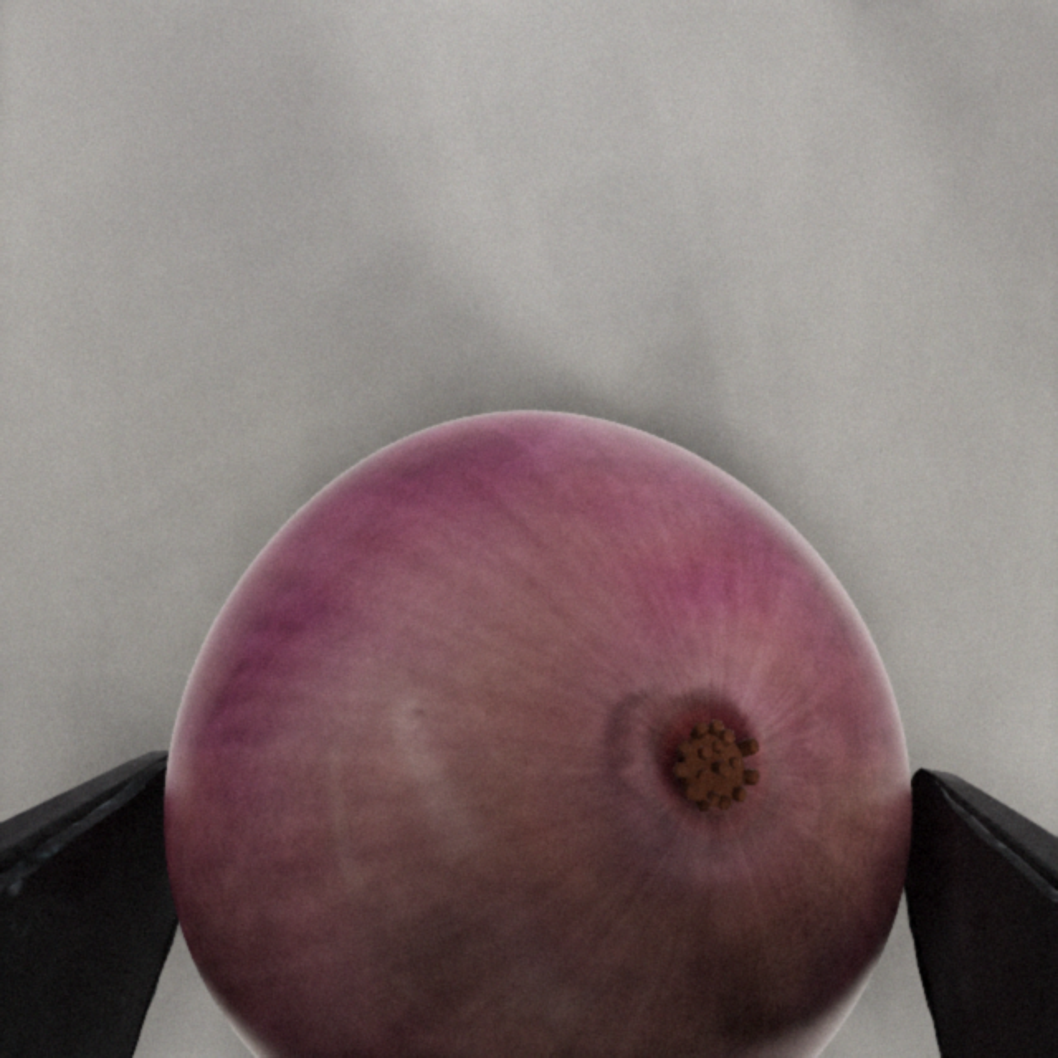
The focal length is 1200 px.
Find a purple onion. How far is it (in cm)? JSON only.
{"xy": [620, 804], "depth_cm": 10.4}
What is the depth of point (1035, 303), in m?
0.163
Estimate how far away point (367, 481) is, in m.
0.121
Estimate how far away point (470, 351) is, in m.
0.167
